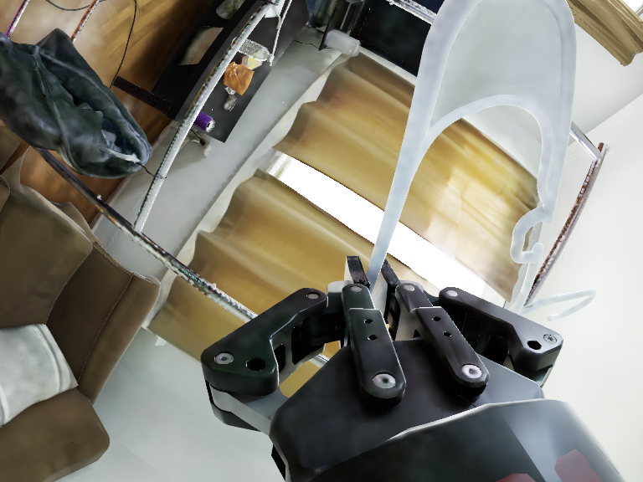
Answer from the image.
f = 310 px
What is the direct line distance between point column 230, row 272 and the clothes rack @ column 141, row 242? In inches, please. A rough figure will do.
about 32 inches
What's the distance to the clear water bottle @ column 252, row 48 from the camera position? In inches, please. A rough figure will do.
about 41 inches
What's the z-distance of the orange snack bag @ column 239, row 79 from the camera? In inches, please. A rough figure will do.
about 46 inches
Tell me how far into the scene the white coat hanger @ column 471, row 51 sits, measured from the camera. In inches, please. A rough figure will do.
about 2 inches
